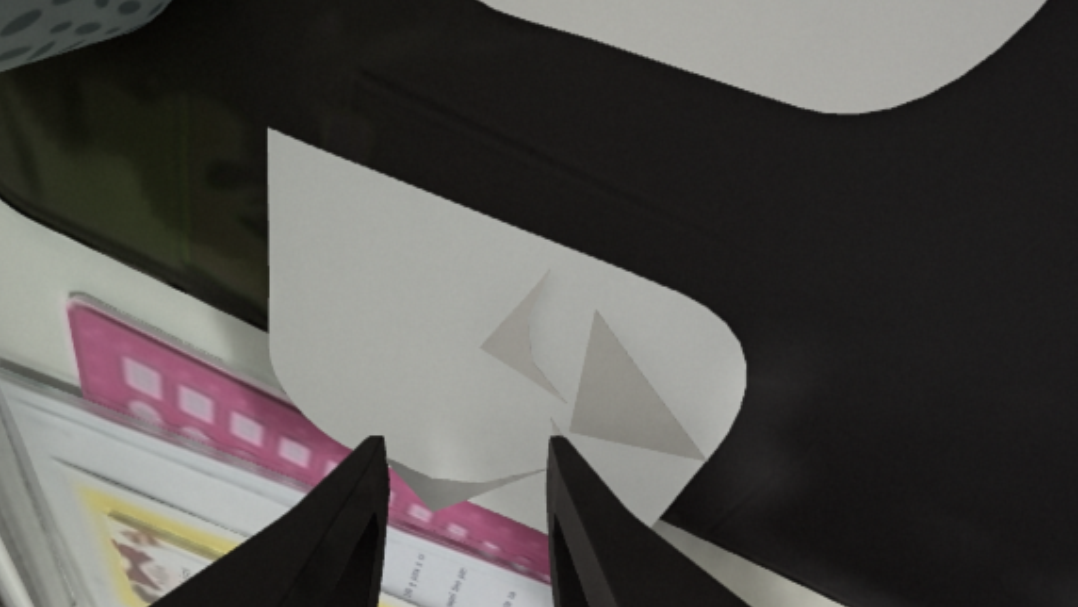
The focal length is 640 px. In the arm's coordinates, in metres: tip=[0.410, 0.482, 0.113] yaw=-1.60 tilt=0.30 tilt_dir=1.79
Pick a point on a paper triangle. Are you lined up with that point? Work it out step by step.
Paper triangle: pixel (609, 394)
Going straight down, the gripper lands at: (505, 373)
Offset right in the image ≈ 0.024 m
Offset up in the image ≈ 0.001 m
Image right, in the arm's axes = (cos(yaw), sin(yaw)) = (cos(-1.60), sin(-1.60)) = (-0.029, -1.000)
Image up, in the arm's axes = (-sin(yaw), cos(yaw)) = (1.000, -0.029)
Move = offset right × image right + offset up × image up = 0.024 × (-0.029, -1.000) + 0.001 × (1.000, -0.029) = (0.000, -0.024) m
New position = tip + move = (0.410, 0.482) + (0.000, -0.024) = (0.410, 0.458) m
Length of the move = √(0.000² + (-0.024)²) = 0.024 m
Lined up (within 0.02 m)? 0.024 ≥ 0.02, so no
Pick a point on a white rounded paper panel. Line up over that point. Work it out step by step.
White rounded paper panel: pixel (392, 334)
Going straight down, the gripper lands at: (505, 373)
Offset right in the image ≈ -0.027 m
Offset up in the image ≈ 0.005 m
Image right, in the arm's axes = (cos(yaw), sin(yaw)) = (cos(-1.60), sin(-1.60)) = (-0.029, -1.000)
Image up, in the arm's axes = (-sin(yaw), cos(yaw)) = (1.000, -0.029)
Move = offset right × image right + offset up × image up = -0.027 × (-0.029, -1.000) + 0.005 × (1.000, -0.029) = (0.006, 0.027) m
New position = tip + move = (0.410, 0.482) + (0.006, 0.027) = (0.416, 0.509) m
Length of the move = √(0.006² + 0.027²) = 0.028 m
Lined up before moving (within 0.02 m)? 0.028 ≥ 0.02, so no
